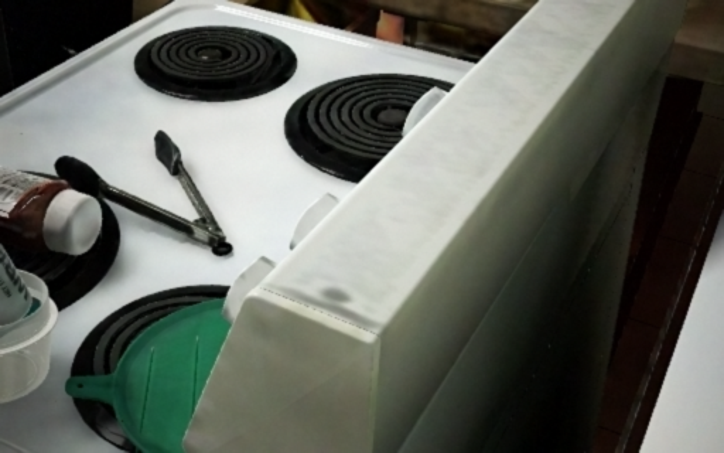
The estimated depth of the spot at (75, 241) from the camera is 813 millimetres.
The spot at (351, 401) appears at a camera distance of 444 millimetres.
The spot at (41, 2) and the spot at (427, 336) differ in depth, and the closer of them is the spot at (427, 336).
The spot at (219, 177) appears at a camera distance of 973 millimetres.
